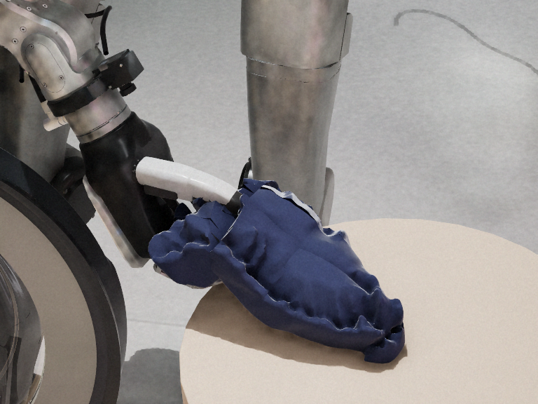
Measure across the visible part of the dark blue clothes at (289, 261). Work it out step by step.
Real size: about 21.2 cm
Edges: (175, 208), (403, 315)
Size in pixels = sqrt((403 - 175)^2 + (315 - 208)^2) = 252 px
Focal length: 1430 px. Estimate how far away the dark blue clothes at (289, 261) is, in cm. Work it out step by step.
Distance = focal length * real size / size in pixels = 1430 * 21.2 / 252 = 120.3 cm
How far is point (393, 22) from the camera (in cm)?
250.0
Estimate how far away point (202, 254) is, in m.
1.124
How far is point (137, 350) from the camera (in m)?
1.842
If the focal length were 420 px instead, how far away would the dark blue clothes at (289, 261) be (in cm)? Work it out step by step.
Distance = focal length * real size / size in pixels = 420 * 21.2 / 252 = 35.3 cm
